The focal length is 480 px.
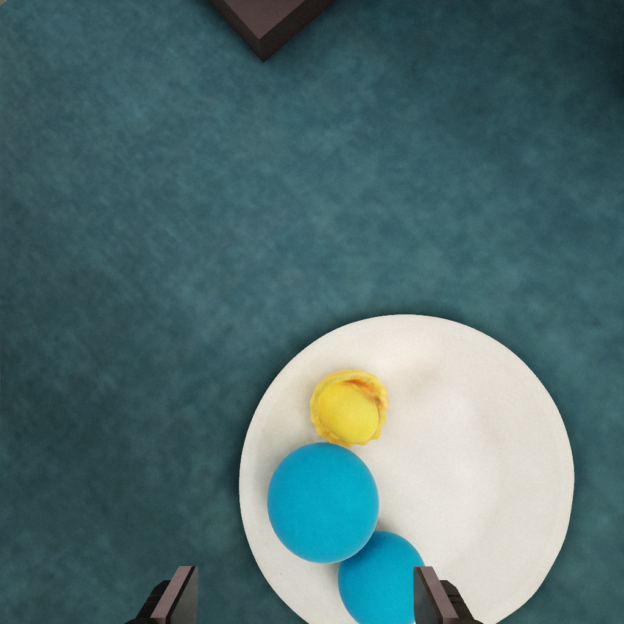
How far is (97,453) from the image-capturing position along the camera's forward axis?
298 millimetres

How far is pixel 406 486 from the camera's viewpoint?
0.29 meters

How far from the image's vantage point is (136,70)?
30.8cm

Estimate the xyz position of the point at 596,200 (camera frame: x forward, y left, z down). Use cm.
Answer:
(30.5, -18.1, -7.1)

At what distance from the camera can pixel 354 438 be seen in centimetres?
26.5

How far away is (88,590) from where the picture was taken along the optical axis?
295 mm

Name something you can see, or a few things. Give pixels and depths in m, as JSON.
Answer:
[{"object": "large blue ball", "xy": [325, 487], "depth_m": 0.239}]

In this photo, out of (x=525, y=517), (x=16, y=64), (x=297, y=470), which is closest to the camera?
(x=297, y=470)

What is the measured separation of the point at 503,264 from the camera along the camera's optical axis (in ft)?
0.99

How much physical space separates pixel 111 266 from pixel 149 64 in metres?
0.13

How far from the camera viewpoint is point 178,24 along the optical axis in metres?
0.31

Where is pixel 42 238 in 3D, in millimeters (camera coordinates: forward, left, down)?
(304, 172, -47)

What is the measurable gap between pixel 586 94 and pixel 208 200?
25.3cm

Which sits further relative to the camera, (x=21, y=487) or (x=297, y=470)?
(x=21, y=487)

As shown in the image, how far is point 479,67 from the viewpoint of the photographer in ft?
1.01

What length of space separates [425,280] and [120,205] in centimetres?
20.0

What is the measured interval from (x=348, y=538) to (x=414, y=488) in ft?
0.24
